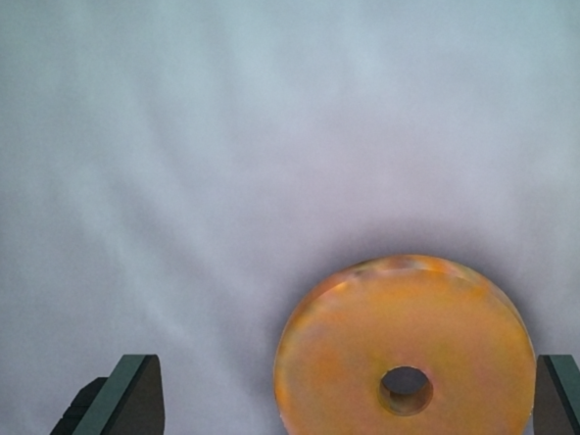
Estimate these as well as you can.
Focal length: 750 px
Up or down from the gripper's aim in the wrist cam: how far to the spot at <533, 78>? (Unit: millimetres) Up: 58 mm.
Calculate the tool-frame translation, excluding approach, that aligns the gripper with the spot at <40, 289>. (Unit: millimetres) Left: 107 mm, then down: 13 mm.
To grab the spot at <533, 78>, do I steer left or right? Right.
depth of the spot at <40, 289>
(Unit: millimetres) Approx. 253 mm.
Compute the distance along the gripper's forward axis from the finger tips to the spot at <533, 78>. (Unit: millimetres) Approx. 77 mm.
